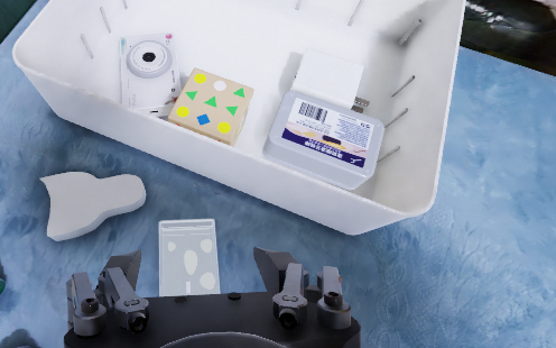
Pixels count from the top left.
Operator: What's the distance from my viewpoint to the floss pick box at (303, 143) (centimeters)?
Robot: Roughly 32.2 cm from the viewpoint.
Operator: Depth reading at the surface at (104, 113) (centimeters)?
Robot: 25.8 cm, roughly.
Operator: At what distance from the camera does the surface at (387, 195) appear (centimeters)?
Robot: It's roughly 32.4 cm from the lens.
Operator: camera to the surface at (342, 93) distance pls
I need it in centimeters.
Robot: 35.7 cm from the camera.
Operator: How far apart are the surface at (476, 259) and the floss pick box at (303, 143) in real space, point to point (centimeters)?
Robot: Straight line: 17.3 cm.
